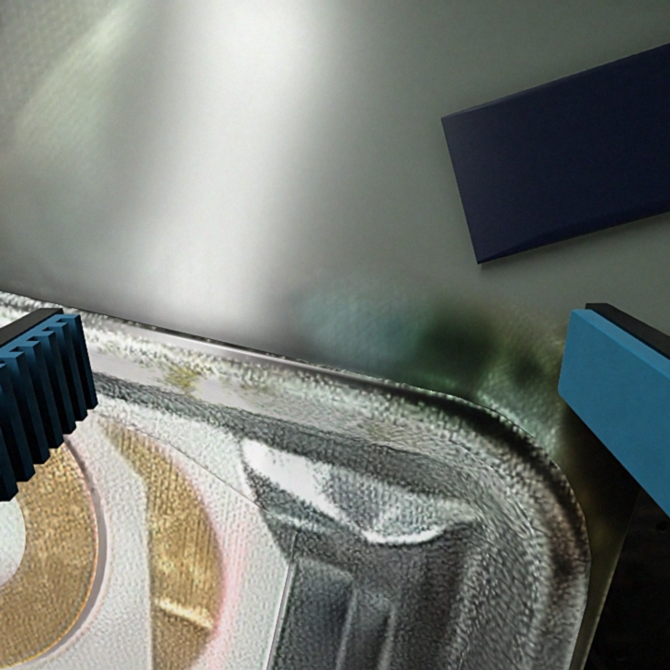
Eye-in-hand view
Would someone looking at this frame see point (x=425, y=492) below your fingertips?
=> Yes.
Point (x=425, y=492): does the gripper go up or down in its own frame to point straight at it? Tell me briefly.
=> Shift down.
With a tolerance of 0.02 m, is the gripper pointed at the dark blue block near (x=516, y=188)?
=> no
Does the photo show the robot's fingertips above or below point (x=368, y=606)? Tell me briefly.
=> In the photo, the robot's fingertips are above point (x=368, y=606).
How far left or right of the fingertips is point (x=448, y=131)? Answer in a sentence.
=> For the fingers to line up with point (x=448, y=131), the hand should shift 0.029 m to the right.
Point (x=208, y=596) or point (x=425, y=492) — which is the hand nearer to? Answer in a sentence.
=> If you compare point (x=208, y=596) and point (x=425, y=492), the one nearest the gripper jaws is point (x=425, y=492).
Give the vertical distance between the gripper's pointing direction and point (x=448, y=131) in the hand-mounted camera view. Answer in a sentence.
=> Seen from the wrist camera, point (x=448, y=131) sits off the gripper axis vertically, at 0.036 m up.
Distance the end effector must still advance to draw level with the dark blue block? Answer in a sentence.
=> Projected onto the approach axis, the distance from the fingertips to the dark blue block comes to 0.043 m.
